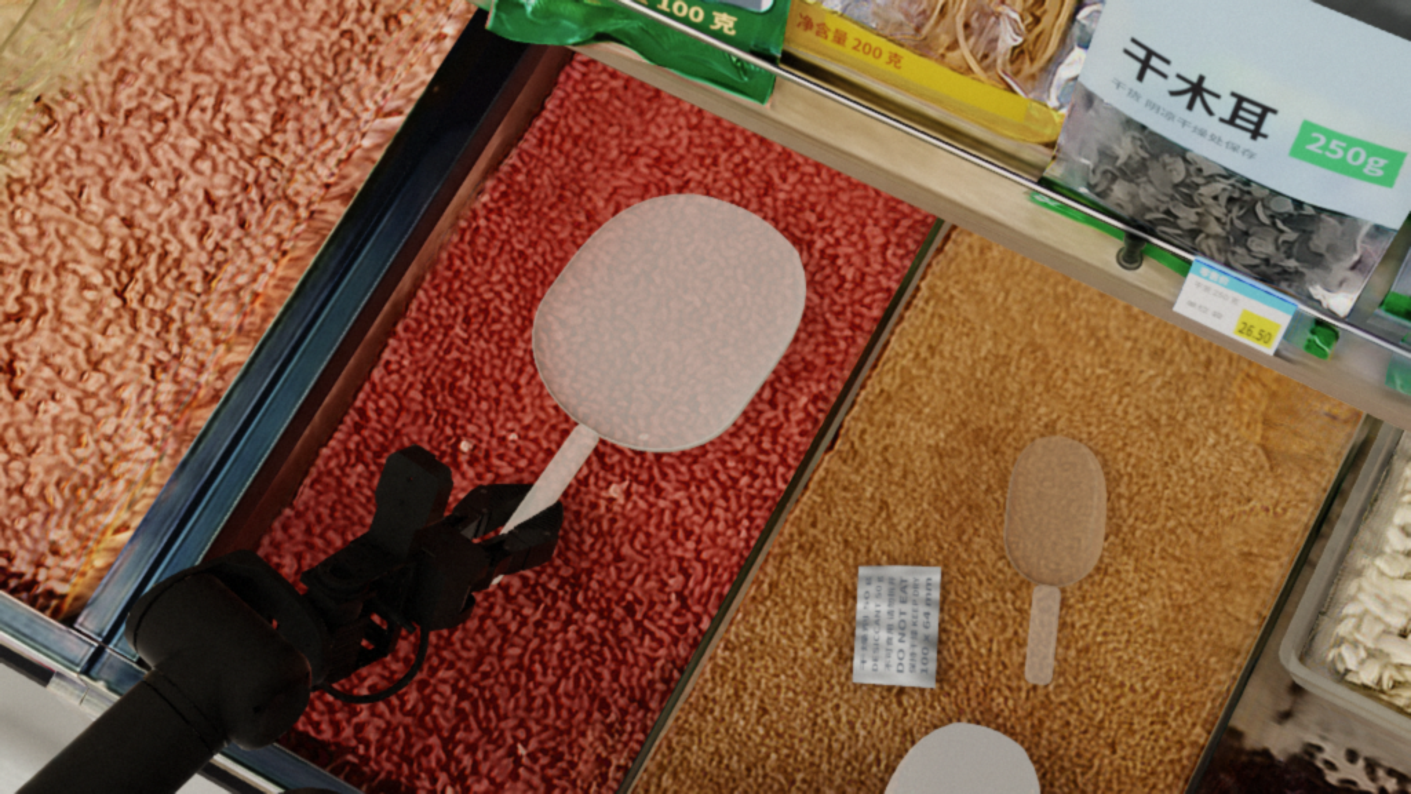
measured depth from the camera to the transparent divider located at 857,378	182cm
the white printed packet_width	7cm
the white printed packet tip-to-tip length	10cm
